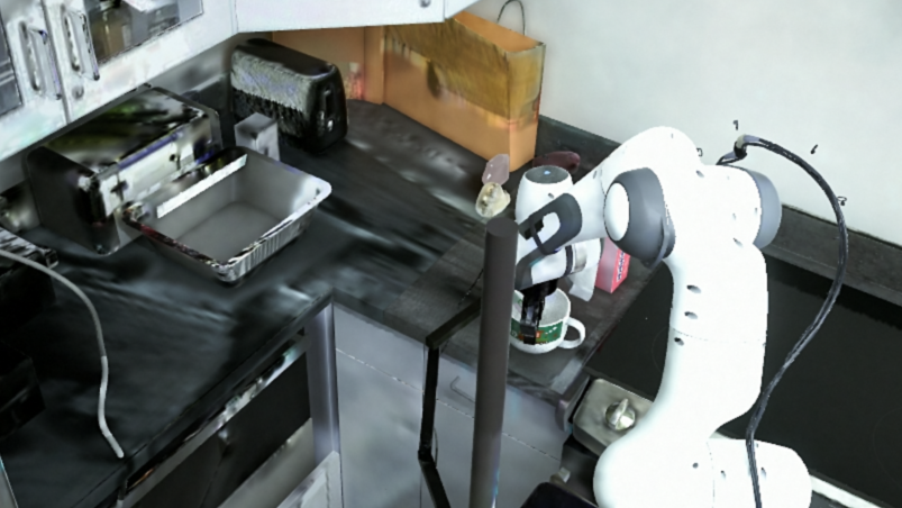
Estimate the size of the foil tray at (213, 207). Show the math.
True size ≈ 30.6 cm
Edge pixels: (167, 259), (289, 165)
Size in the image = √((289 - 167)² + (259 - 165)²) = 154 px
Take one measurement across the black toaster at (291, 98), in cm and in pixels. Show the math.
True size ≈ 28.1 cm
Edge pixels: (230, 75), (348, 119)
Size in the image = √((348 - 230)² + (119 - 75)²) = 126 px
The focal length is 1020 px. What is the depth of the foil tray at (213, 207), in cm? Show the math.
Depth = focal length · true size / size in the image = 1020 · 30.6 / 154 = 202.7 cm
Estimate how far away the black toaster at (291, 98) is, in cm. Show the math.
Depth = focal length · true size / size in the image = 1020 · 28.1 / 126 = 227.5 cm
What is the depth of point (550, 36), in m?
2.247
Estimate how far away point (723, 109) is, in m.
2.122
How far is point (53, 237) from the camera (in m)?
2.033
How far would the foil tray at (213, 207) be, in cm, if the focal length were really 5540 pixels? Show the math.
Depth = focal length · true size / size in the image = 5540 · 30.6 / 154 = 1100.8 cm
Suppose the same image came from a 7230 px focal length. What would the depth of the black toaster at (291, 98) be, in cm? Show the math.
Depth = focal length · true size / size in the image = 7230 · 28.1 / 126 = 1612.4 cm
